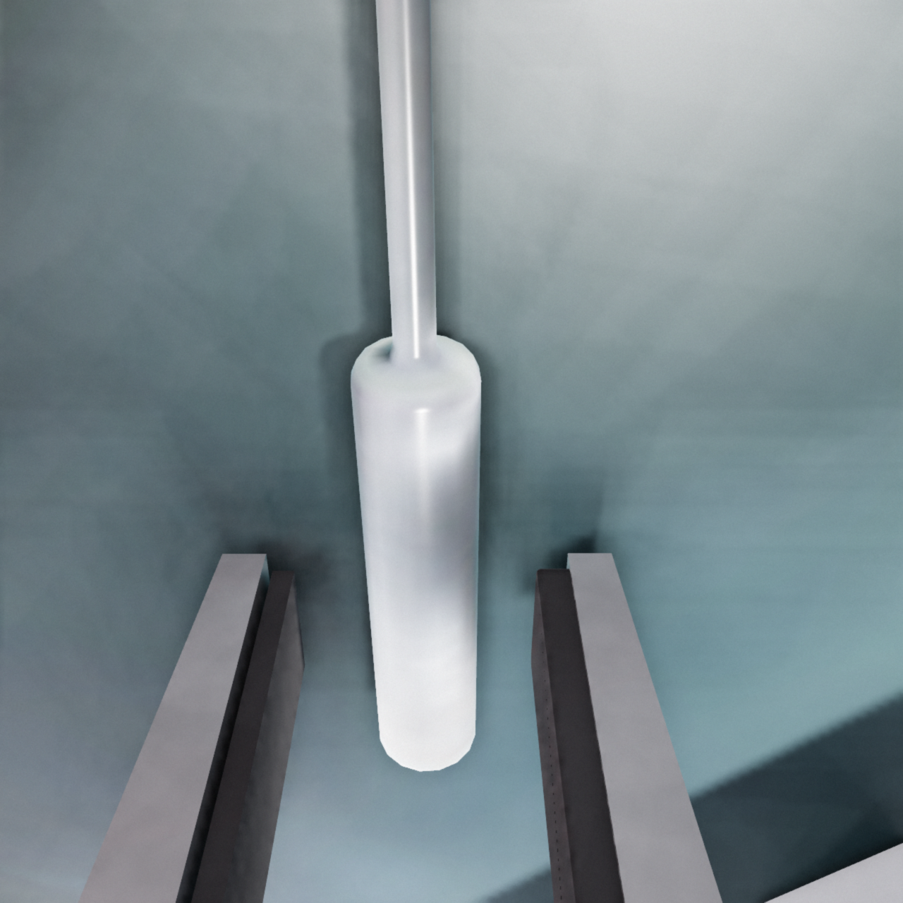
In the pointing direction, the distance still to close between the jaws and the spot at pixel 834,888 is 1 cm.
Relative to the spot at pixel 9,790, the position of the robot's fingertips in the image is higher.
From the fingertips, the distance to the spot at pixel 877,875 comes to 8 cm.
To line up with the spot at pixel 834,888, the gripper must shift right.
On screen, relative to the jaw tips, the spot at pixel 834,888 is lower.
